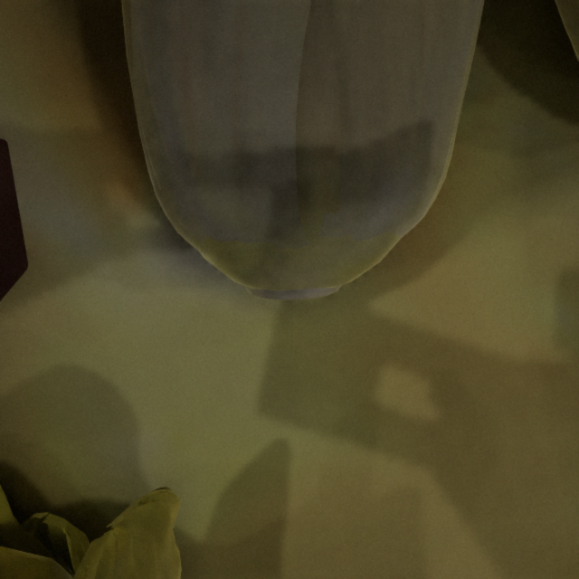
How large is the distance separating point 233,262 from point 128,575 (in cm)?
6.6

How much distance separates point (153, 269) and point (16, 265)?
0.103 m

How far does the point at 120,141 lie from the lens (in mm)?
195

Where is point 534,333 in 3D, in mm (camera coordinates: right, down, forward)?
(76, 14, 211)

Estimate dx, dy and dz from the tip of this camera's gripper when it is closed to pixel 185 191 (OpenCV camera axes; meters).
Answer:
(-0.024, -0.003, 0.031)

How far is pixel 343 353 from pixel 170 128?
0.316 feet

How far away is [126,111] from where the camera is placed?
0.638 ft

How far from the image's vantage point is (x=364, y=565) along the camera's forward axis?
210mm

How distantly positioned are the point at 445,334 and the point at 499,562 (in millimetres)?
75

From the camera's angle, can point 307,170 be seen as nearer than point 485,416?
Yes

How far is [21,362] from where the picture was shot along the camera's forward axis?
0.196 metres

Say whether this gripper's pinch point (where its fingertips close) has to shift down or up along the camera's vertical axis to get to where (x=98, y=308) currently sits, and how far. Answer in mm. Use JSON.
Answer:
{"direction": "down", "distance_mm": 22}

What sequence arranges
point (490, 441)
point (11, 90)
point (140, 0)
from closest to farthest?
point (140, 0) < point (11, 90) < point (490, 441)

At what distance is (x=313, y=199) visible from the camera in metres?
0.134

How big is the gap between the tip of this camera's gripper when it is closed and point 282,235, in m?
0.031

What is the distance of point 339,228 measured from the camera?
139mm

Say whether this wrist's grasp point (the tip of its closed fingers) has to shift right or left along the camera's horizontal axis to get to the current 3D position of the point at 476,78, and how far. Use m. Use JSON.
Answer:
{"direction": "right", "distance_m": 0.053}

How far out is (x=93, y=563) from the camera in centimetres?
12.0

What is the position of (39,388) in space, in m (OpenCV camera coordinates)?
(-0.072, 0.029, 0.197)

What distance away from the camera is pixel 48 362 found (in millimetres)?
197

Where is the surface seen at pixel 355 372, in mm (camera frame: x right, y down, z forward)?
(20, 25, 206)

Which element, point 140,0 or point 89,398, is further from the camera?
point 89,398

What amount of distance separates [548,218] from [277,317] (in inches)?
3.49

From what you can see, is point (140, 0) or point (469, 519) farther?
point (469, 519)

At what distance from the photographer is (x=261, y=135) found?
4.98 inches

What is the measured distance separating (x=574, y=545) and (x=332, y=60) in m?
0.175

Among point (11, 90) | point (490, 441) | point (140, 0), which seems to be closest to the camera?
point (140, 0)
